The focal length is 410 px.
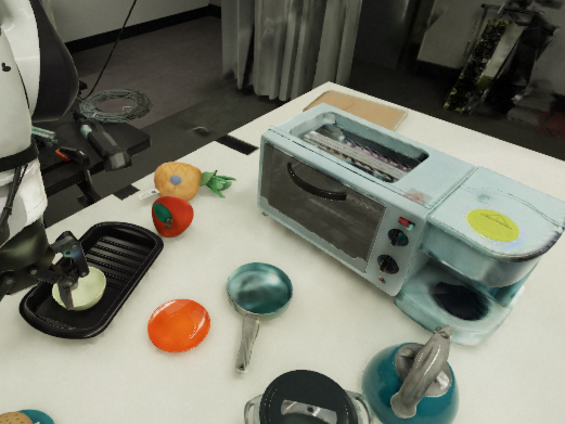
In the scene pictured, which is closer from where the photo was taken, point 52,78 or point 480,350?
point 52,78

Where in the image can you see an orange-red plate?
(164, 329)

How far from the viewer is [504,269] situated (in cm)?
56.6

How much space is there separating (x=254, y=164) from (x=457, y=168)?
0.481m

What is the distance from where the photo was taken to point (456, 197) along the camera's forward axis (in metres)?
0.625

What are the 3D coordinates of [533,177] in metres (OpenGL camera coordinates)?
(0.605, 0.085, -1.084)

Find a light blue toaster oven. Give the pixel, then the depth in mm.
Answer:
(490, 231), 575 mm

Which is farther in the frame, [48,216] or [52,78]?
[48,216]

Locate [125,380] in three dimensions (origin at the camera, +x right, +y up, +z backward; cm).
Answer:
(-22.5, -24.0, -57.0)

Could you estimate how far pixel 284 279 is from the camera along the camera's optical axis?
729 millimetres

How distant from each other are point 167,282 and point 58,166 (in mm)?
377

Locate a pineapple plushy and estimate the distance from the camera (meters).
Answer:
[189,178], 0.849 meters

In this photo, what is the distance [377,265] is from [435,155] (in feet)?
0.678

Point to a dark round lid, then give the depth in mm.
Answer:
(293, 405), 478 mm

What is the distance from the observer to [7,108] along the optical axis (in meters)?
0.317

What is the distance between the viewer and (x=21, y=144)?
0.344m

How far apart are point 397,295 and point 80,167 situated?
67.9 centimetres

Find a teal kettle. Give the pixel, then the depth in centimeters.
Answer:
(425, 422), 53.9 centimeters

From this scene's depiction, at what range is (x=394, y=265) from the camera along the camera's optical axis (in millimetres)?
662

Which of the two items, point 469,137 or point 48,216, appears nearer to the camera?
point 469,137

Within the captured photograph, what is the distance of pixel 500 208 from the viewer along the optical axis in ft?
2.017

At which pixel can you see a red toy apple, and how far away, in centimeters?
(172, 217), 75.6 centimeters

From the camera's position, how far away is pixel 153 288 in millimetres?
697
